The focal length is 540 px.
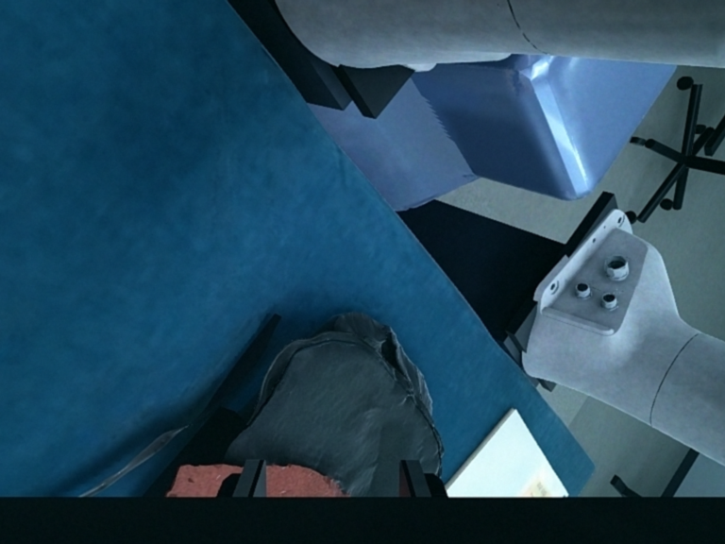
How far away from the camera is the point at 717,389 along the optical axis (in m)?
0.510

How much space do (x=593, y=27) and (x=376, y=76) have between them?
17.6 cm

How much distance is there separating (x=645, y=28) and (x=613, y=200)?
0.491 m

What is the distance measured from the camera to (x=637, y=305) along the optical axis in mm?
582

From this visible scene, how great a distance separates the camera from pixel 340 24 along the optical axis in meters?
0.289

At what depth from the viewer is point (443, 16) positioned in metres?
0.244

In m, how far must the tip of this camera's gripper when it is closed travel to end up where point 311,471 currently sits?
0.196

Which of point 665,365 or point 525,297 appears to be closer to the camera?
point 665,365

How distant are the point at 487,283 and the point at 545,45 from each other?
46.2 cm

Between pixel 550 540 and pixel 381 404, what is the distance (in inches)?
15.56

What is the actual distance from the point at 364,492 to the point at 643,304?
1.152 feet

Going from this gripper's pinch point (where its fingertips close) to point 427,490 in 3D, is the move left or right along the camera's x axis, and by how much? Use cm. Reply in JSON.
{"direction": "right", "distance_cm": 3.2}

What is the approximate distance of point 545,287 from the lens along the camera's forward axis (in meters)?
0.604

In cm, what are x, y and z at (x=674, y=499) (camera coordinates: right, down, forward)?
(2.8, 2.0, 5.0)

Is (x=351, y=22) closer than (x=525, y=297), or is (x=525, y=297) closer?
(x=351, y=22)

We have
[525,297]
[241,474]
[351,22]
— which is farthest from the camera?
[525,297]

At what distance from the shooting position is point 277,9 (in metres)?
0.309

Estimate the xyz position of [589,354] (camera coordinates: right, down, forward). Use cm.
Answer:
(23.9, 8.7, 58.6)

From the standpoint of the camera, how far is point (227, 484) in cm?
18.8

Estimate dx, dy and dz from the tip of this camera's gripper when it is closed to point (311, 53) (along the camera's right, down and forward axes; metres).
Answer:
(-0.020, -0.214, 0.134)

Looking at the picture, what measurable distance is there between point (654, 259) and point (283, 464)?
47.2 cm

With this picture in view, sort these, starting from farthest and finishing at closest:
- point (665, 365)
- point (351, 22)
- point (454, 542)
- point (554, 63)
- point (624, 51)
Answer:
point (665, 365) > point (554, 63) > point (351, 22) > point (624, 51) > point (454, 542)

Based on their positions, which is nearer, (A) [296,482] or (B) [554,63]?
(A) [296,482]

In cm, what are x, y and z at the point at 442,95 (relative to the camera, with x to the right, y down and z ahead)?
(7.8, -17.3, 53.8)

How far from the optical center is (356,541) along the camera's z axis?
43 mm

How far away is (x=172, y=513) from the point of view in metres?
0.046

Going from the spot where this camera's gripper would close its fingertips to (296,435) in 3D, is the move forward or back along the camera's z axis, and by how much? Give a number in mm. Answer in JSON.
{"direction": "forward", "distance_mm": 175}
